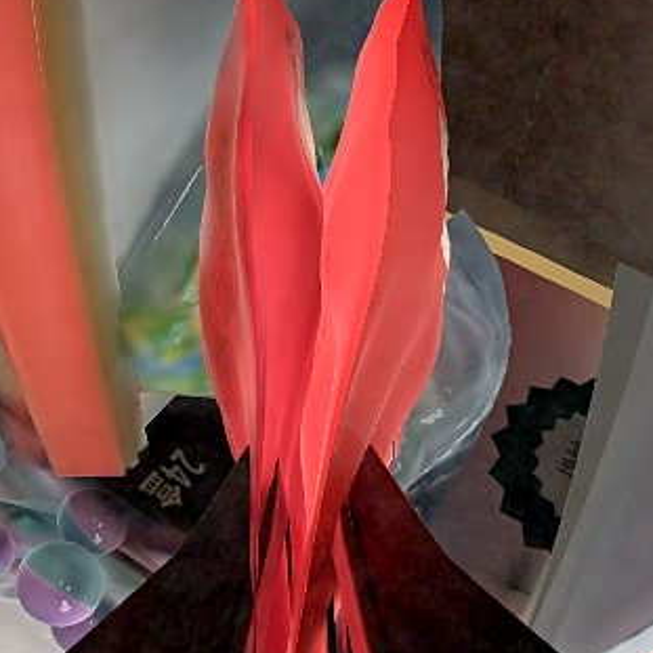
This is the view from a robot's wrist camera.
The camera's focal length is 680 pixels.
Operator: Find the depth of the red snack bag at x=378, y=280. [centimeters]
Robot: 8.0
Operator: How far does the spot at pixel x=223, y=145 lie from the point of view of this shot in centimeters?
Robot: 11.9
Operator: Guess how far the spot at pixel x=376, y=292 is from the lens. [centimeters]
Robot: 7.9
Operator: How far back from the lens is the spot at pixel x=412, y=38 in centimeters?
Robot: 12.7
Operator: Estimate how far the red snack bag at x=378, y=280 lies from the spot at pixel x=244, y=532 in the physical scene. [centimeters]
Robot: 3.3
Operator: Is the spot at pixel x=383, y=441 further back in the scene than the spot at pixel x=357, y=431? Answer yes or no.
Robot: Yes
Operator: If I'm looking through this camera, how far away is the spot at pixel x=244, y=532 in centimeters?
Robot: 6.8
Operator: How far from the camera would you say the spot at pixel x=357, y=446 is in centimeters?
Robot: 7.8
